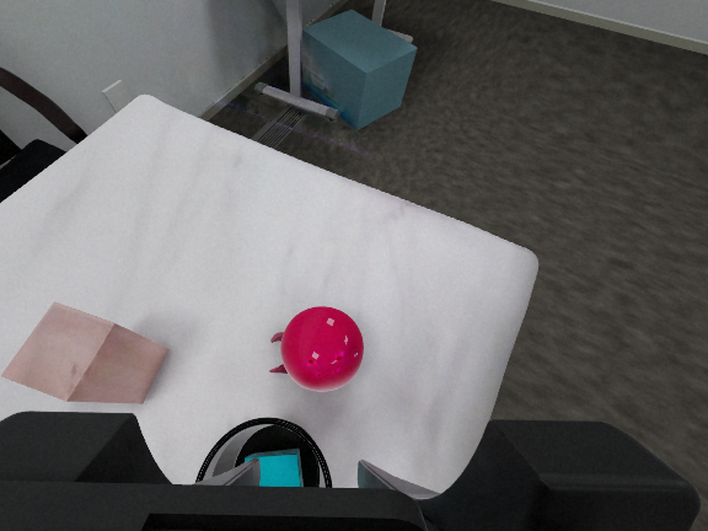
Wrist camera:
(1) Not the pixel distance, the real one: how far is the pink wooden block @ [65, 366] from the spot at pixel [629, 448], in cm? Just the number.
Solution: 29.3
(2) Not the pixel distance, the real one: how far is the spot at pixel [573, 386] from the spot at pixel [334, 370], in cm? Just the number.
Solution: 116.4
(3) Not the pixel distance, the real one: how far is the spot at pixel [59, 257] from the spot at pixel [240, 331], in cm? Just the number.
Solution: 26.2
(4) Not the pixel distance, the real one: how far is the spot at pixel [132, 169] from the spot at pixel [543, 246], in cm? Just the number.
Solution: 147.0
(5) Could you check if the pink wooden block @ [65, 366] is closer to the camera than 40 centimetres? Answer yes or no.
Solution: yes
(6) How far off is the spot at pixel [132, 169] from whoever took this picture, in cm? Just the number.
Solution: 39.4
(7) How far is the spot at pixel [543, 246] beyond the spot at pixel [629, 448] as seen from the camera, in cm? Just the number.
Solution: 132.2
